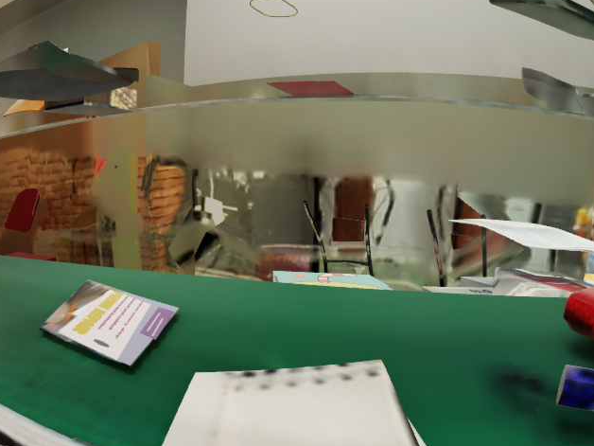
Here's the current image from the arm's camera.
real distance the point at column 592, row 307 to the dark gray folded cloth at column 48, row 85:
49.9 cm.
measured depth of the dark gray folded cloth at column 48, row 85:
35.6 cm.
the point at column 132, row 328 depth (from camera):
16.3 cm.
